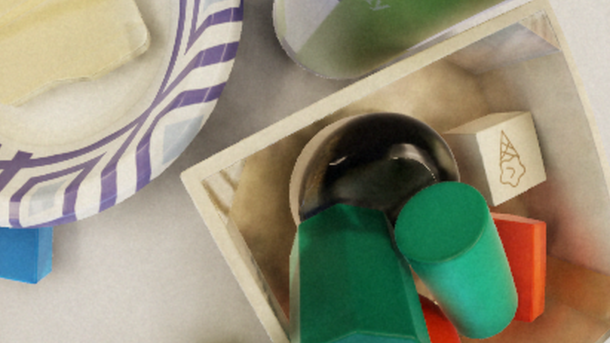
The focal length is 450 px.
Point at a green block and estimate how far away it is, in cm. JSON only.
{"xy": [355, 265], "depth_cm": 11.9}
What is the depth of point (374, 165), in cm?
13.7
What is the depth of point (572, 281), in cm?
16.3
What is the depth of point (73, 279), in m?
0.173
